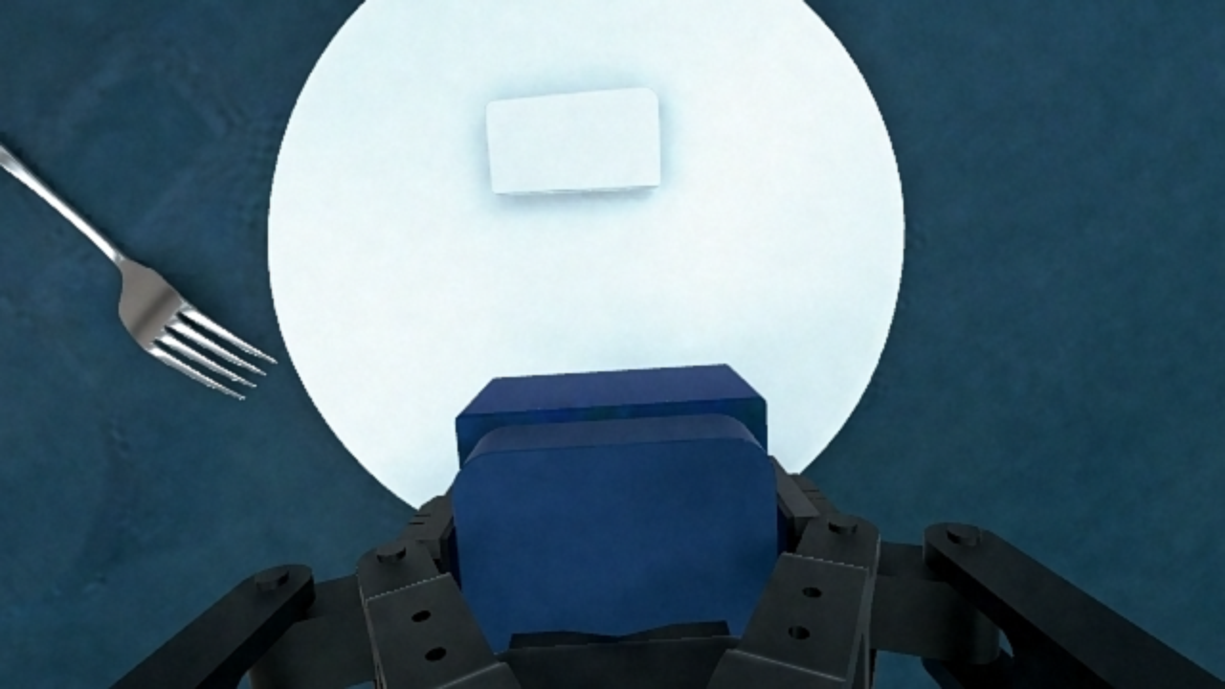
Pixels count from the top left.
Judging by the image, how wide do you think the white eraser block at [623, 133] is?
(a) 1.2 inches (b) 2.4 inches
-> a
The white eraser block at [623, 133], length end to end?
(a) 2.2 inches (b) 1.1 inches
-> a
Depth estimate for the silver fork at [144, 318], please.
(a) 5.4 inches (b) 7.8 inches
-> b
